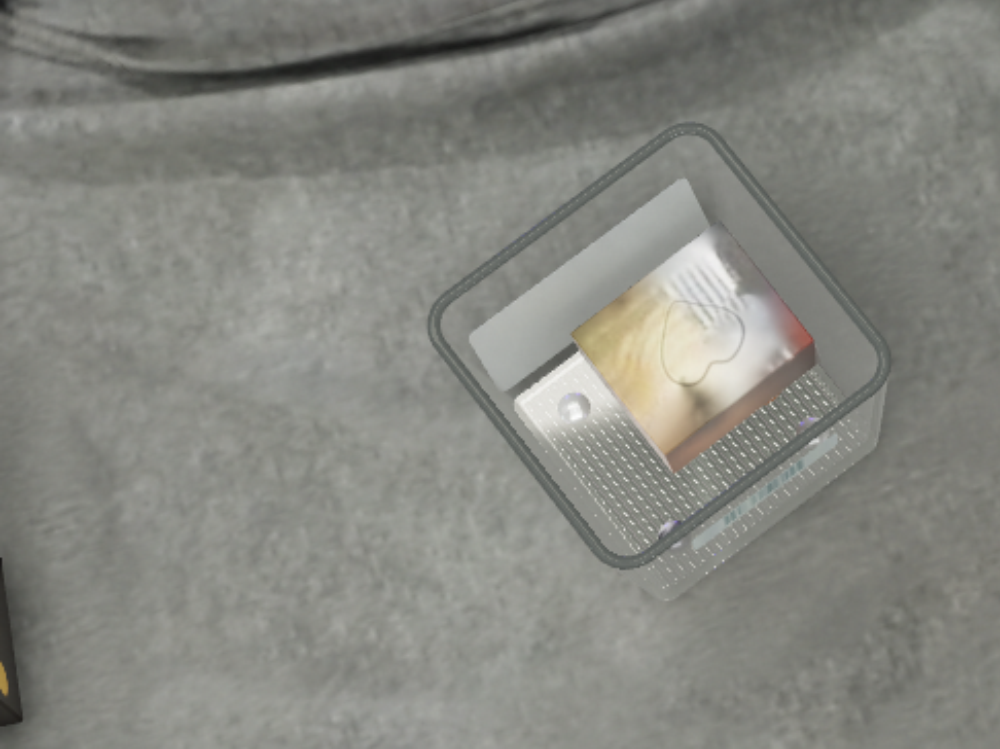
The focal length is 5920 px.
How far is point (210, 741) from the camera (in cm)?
172.4
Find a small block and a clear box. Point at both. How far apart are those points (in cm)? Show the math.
Small block: at (696, 342), depth ≈ 172.4 cm
Clear box: at (838, 414), depth ≈ 166.0 cm
Difference in the image plane ≈ 4.7 cm
Depth difference = 172.4 - 166.0 = 6.4 cm
Distance = √(difference in the image plane² + depth difference²) = √(4.7² + 6.4²) = 7.9 cm
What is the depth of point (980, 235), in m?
1.76
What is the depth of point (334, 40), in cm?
179.5
